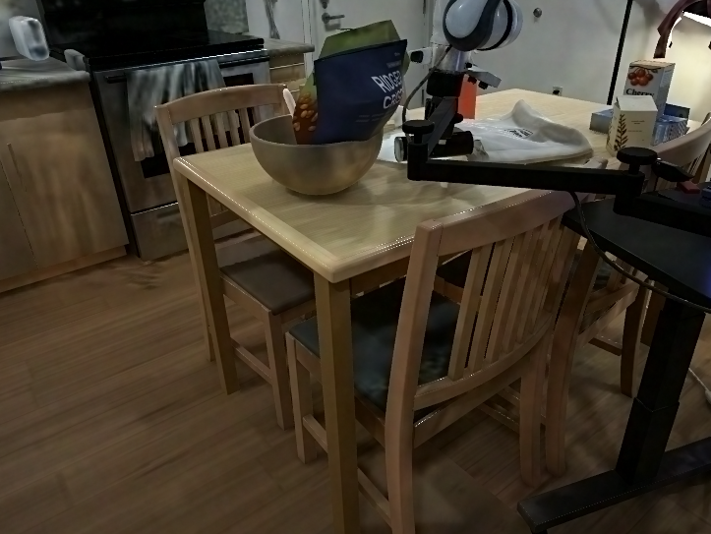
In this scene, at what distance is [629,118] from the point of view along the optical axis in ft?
4.184

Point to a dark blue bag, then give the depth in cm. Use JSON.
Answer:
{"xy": [360, 109], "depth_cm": 100.9}

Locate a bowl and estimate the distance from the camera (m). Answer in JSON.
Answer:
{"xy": [278, 145], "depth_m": 1.049}

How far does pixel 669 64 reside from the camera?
54.68 inches

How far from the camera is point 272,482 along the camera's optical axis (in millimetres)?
1443

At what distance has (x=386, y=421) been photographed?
1015mm

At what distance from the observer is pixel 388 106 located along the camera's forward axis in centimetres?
102.4

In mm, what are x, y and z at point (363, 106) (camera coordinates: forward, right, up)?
(1005, 14, 289)

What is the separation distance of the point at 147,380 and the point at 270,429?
49.9 centimetres

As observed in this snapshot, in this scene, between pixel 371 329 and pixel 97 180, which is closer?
pixel 371 329

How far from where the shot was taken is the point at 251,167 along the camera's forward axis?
1.339 metres

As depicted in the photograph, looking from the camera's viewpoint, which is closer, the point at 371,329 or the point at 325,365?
the point at 325,365

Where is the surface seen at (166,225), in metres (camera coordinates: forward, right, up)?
(2.528, -0.856, 0.187)

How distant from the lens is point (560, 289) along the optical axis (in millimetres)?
1152

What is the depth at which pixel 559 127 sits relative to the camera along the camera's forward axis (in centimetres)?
132.5

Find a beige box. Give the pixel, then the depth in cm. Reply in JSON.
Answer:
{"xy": [632, 123], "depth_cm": 127.9}

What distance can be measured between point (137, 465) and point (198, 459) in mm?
163

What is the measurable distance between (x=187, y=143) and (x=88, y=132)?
0.387 m

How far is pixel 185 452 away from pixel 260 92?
3.524 feet

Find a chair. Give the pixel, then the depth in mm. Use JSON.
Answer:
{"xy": [430, 375], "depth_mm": 1147}
